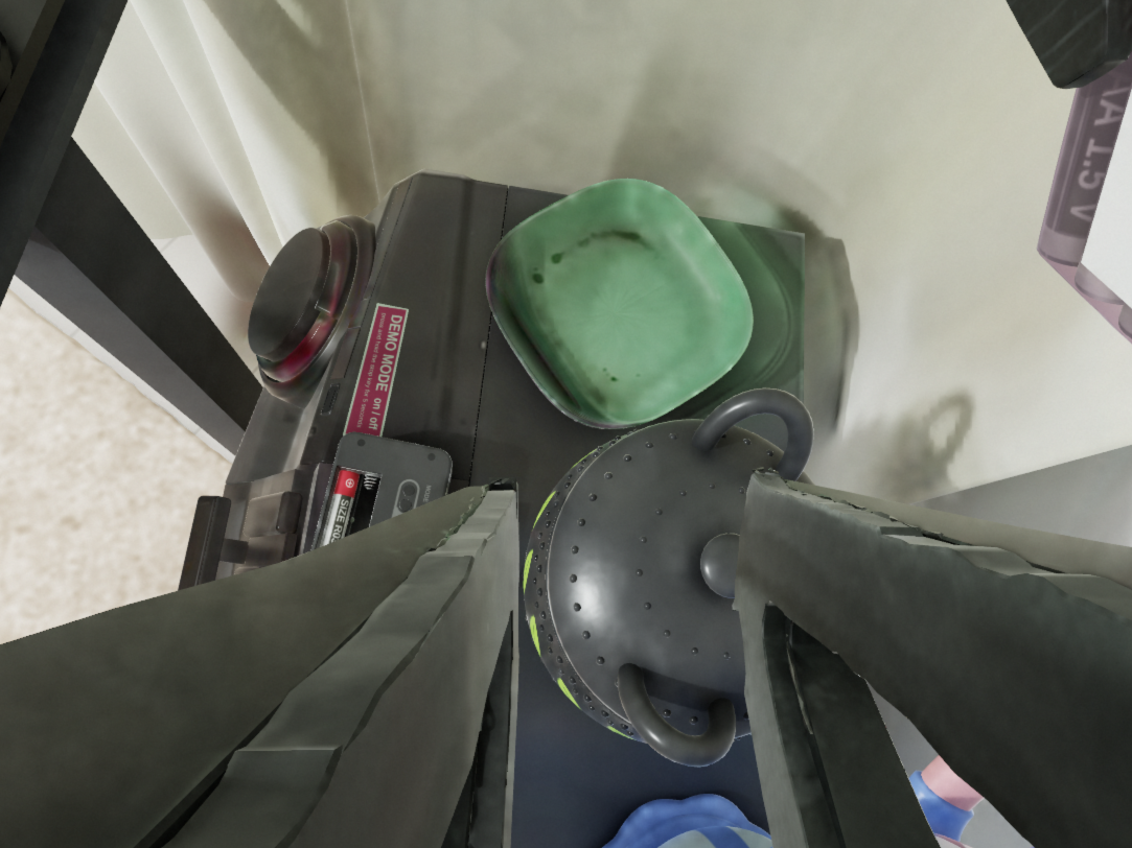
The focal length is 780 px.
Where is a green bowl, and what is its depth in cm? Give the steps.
Location: (601, 318)
Endpoints: (553, 203), (685, 401)
Apparent size = √((685 - 553)² + (401 - 203)²) = 238 px
Real size ≈ 13.4 cm
Depth = focal length × real size / apparent size = 780 × 13.4 / 238 = 43.9 cm
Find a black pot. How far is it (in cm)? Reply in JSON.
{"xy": [554, 651], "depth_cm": 29.4}
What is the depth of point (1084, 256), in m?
0.097
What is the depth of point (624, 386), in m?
0.437
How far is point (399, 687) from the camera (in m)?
0.024
